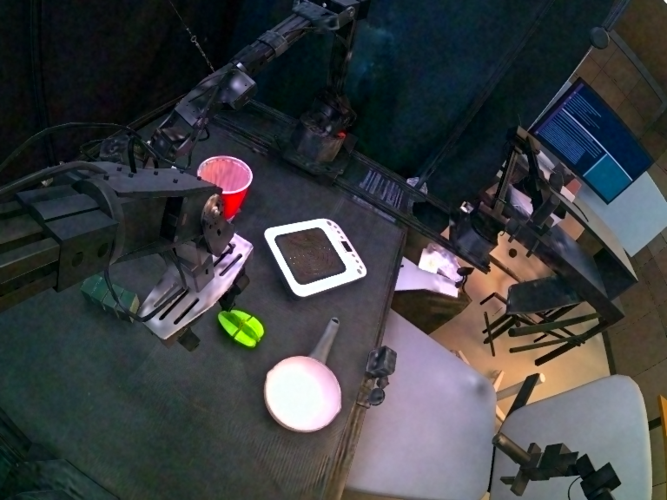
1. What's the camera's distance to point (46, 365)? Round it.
30 cm
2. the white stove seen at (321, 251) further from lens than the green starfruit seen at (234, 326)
yes
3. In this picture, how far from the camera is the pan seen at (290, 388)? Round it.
45 cm
